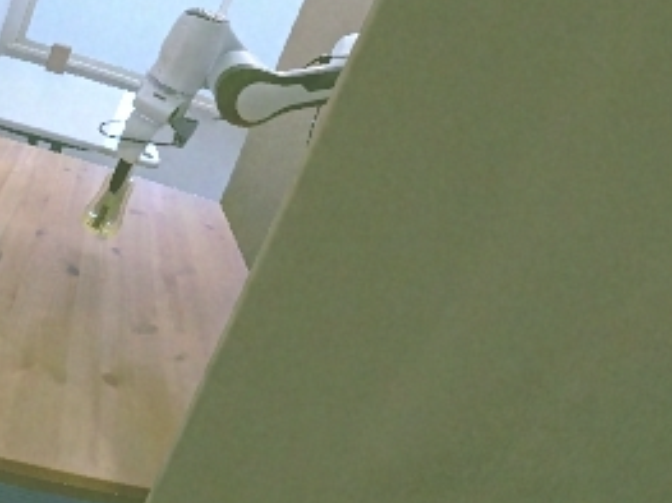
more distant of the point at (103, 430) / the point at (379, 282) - the point at (103, 430)
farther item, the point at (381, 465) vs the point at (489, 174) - the point at (381, 465)
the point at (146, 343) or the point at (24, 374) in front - the point at (24, 374)
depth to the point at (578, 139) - 539 millimeters
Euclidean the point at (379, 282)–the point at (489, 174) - 136 millimeters
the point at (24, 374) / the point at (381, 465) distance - 452 millimeters
